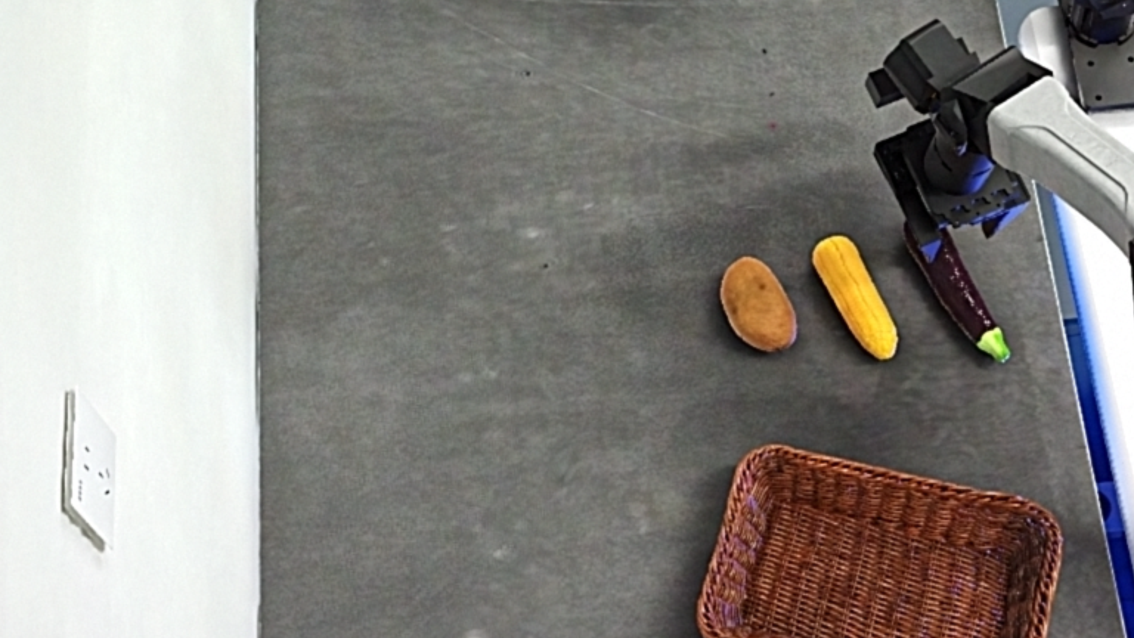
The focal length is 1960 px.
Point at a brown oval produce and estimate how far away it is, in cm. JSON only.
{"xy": [743, 297], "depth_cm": 181.6}
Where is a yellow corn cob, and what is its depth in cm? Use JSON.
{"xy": [842, 263], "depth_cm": 183.7}
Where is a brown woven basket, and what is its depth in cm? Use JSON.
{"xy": [1022, 615], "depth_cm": 167.3}
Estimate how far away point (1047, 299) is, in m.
1.86
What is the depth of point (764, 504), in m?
1.76
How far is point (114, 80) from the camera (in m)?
1.47
